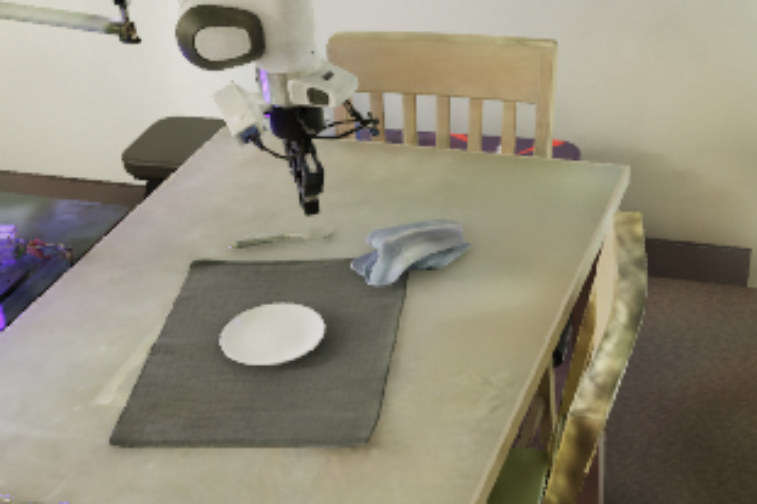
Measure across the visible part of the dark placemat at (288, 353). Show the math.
Physical size: about 33.2 cm
Opposite edges: (149, 353), (391, 353)
Size in pixels = 391 - 149 = 242 px
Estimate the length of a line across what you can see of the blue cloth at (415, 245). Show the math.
Physical size: about 17.5 cm
Opposite edges: (350, 267), (462, 230)
Size in pixels = sqrt((462 - 350)^2 + (267 - 230)^2) = 118 px
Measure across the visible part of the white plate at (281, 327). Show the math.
Physical size: about 14.0 cm
Opposite edges: (222, 334), (323, 334)
Size in pixels = 323 - 222 = 101 px
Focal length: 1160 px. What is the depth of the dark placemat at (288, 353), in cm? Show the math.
Distance from the camera = focal length * physical size / size in pixels = 1160 * 33.2 / 242 = 159.1 cm
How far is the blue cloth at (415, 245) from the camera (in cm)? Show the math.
Distance from the camera = focal length * physical size / size in pixels = 1160 * 17.5 / 118 = 172.0 cm
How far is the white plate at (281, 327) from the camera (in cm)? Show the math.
Distance from the camera = focal length * physical size / size in pixels = 1160 * 14.0 / 101 = 160.8 cm
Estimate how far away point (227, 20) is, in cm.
144.2
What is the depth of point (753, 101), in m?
2.65
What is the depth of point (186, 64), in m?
3.08
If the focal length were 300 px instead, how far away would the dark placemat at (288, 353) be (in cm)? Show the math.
Distance from the camera = focal length * physical size / size in pixels = 300 * 33.2 / 242 = 41.2 cm
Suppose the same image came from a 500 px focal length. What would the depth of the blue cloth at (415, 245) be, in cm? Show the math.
Distance from the camera = focal length * physical size / size in pixels = 500 * 17.5 / 118 = 74.2 cm
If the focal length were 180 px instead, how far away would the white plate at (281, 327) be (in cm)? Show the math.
Distance from the camera = focal length * physical size / size in pixels = 180 * 14.0 / 101 = 25.0 cm
